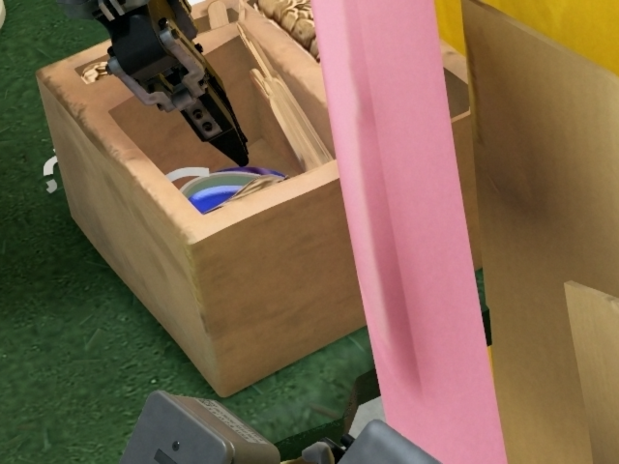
The wooden sticks at 287,114 — depth? Give it in feet. Reply in plain English.

Along the camera's viewing axis, the wooden sticks at 287,114 is 4.6ft out.

Between the folded cardboard at 610,359 and the wooden sticks at 287,114, how far is it? Give it in feet. Reply in plain English.

The vector from the wooden sticks at 287,114 to the folded cardboard at 610,359 has a length of 0.8ft.

For my depth test, please say which of the spot at pixel 374,461 and the pink tube at 443,344 is the farther object. Reply in plain English.

Of the spot at pixel 374,461 and the pink tube at 443,344, the more remote from the camera is the pink tube at 443,344.

the camera and the spot at pixel 427,212 more than 7.7ft apart? True or false?

false

Along the viewing direction, how far away is the spot at pixel 111,201? Give it in feet. Reply in plain English.

The spot at pixel 111,201 lies at roughly 4.6ft from the camera.

In the actual world, the pink tube at 443,344 is how far from the spot at pixel 536,414? Give it in feet. Reply in plain English.

The Euclidean distance from the pink tube at 443,344 to the spot at pixel 536,414 measures 0.4ft.

I want to know how far the folded cardboard at 610,359 is from the camera. Give it in feet. Reply in plain English.

Along the camera's viewing axis, the folded cardboard at 610,359 is 4.1ft out.

